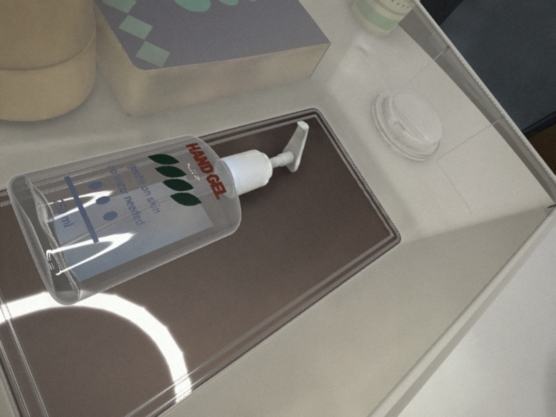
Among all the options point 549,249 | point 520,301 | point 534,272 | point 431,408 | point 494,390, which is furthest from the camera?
point 549,249

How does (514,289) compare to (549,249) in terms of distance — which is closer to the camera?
(514,289)

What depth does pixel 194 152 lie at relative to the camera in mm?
194

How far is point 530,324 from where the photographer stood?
0.313m

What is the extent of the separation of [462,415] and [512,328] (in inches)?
4.32

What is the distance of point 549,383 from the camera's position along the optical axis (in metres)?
0.291

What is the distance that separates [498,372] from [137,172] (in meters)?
0.327

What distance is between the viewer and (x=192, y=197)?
180 millimetres

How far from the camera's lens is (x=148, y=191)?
6.76 inches

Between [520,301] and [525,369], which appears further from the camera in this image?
[520,301]

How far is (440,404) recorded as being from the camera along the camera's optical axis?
9.38 inches

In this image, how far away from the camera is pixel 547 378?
0.293 m

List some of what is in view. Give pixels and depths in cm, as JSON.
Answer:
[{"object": "sanitizer bottle", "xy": [64, 205], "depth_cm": 15.3}]

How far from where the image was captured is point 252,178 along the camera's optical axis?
0.215 m

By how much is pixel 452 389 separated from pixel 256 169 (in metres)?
0.227

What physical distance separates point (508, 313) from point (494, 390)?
0.079 metres

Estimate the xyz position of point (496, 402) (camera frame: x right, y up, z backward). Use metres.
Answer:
(0.178, -0.158, -0.259)

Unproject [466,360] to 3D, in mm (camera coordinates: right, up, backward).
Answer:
(157, -127, -264)
